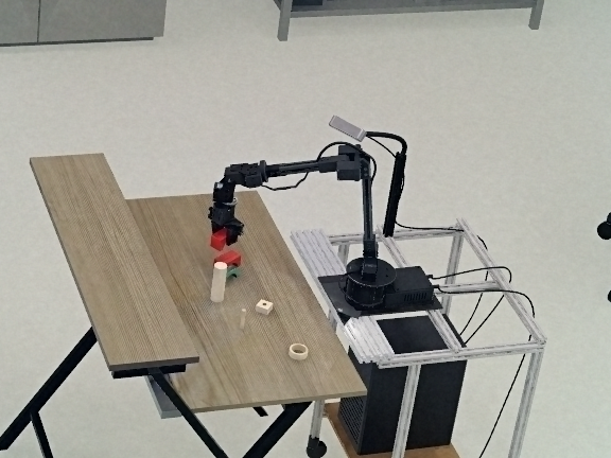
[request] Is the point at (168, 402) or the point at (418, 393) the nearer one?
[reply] point at (168, 402)
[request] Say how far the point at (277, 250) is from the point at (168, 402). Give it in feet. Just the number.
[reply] 2.1
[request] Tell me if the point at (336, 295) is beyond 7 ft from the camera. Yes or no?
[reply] yes
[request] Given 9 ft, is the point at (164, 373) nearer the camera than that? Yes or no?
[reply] no
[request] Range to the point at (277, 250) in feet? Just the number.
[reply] 14.8
